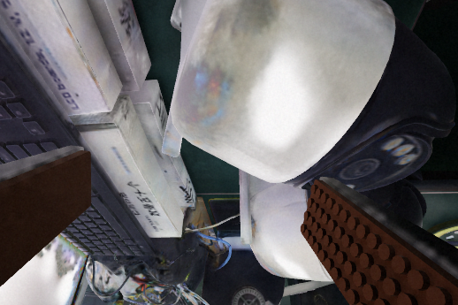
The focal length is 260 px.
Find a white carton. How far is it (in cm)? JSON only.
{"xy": [54, 3], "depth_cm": 16.4}
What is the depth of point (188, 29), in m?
0.175
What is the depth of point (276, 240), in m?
0.255
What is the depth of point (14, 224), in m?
0.054
